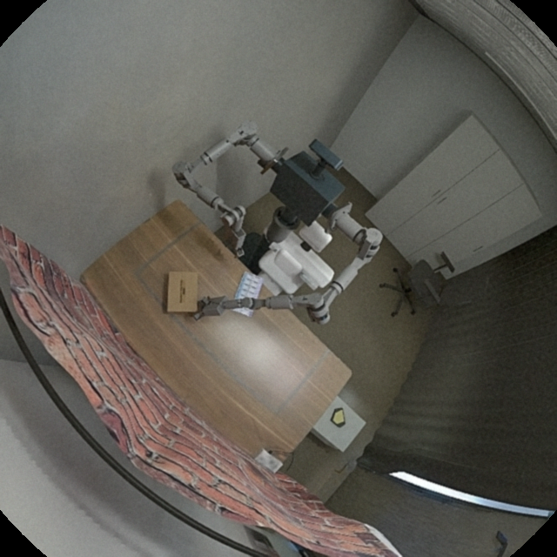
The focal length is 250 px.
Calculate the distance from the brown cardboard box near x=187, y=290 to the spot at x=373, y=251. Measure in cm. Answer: 88.2 centimeters
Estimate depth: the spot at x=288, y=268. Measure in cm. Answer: 156.7 centimeters
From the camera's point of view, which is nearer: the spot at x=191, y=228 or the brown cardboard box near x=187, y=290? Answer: The brown cardboard box near x=187, y=290
